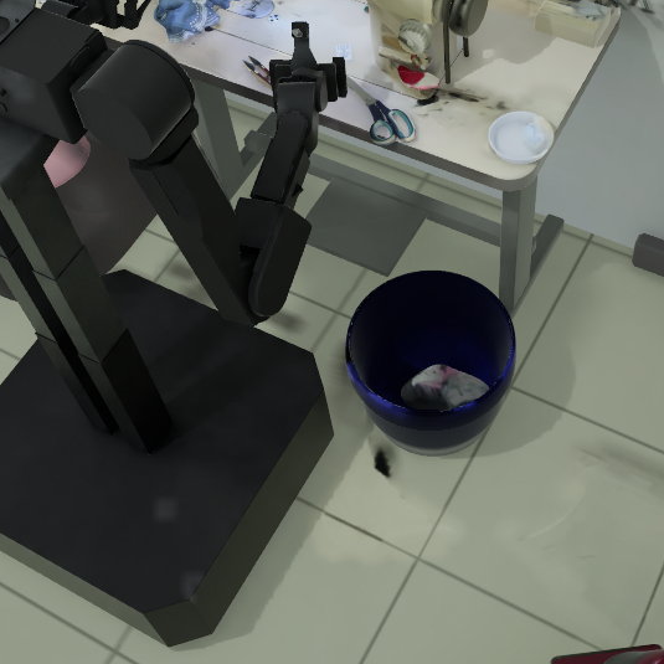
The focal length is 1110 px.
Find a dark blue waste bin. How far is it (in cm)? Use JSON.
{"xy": [448, 349], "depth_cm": 246.0}
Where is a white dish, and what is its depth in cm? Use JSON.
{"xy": [525, 144], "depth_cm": 187.9}
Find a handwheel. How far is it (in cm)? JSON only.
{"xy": [467, 15], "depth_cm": 181.2}
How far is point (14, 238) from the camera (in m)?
1.707
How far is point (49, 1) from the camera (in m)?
1.918
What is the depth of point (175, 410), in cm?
221.7
